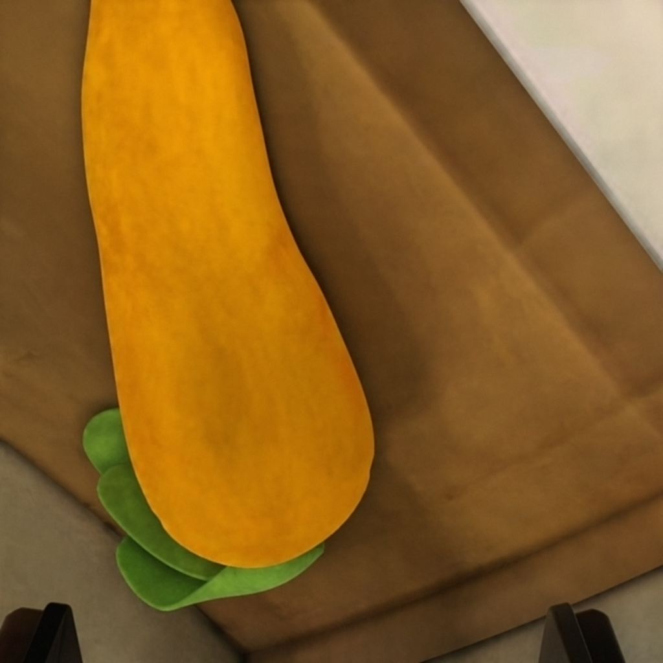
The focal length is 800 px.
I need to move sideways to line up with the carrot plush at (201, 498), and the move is 1.8 centimetres left.
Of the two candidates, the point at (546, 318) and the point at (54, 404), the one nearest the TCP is the point at (546, 318).
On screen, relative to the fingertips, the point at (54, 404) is higher.
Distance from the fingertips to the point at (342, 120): 7.6 centimetres.
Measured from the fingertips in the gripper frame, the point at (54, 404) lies 6.1 centimetres left, 1.4 centimetres down and 7.4 centimetres forward.
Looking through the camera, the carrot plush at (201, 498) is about 12.8 centimetres away.
